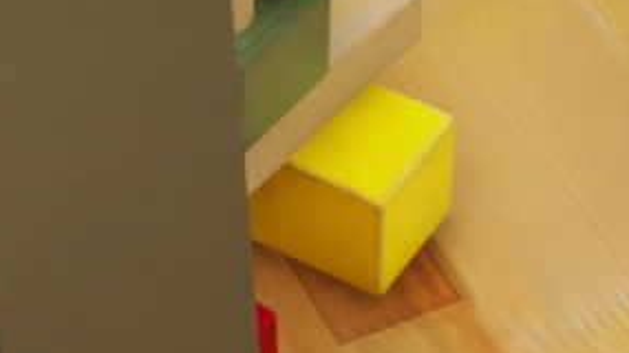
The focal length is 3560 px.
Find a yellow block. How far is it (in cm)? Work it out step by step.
Pixel: (367, 186)
Edges: (302, 262), (427, 105)
Apparent span = sqrt((427 - 302)^2 + (262 - 105)^2) = 201 px
Real span ≈ 4.1 cm
Distance from the camera = focal length * real span / apparent span = 3560 * 4.1 / 201 = 72.6 cm
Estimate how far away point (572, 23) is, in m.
0.76
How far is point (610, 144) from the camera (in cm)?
73.9
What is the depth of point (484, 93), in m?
0.75
